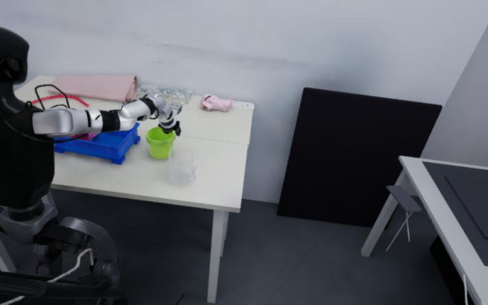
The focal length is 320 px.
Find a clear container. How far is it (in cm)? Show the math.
Location: (180, 173)
Edge pixels: (181, 146), (184, 184)
Apparent size = sqrt((184 - 181)**2 + (184 - 146)**2) = 38 px
Real size ~ 14.4 cm
Depth = focal length * real size / apparent size = 320 * 14.4 / 38 = 121.3 cm
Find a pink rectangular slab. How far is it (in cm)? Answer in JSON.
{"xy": [128, 86], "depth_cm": 168.8}
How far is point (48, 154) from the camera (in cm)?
92.3
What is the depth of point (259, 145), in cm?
199.2
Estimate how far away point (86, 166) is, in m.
1.25
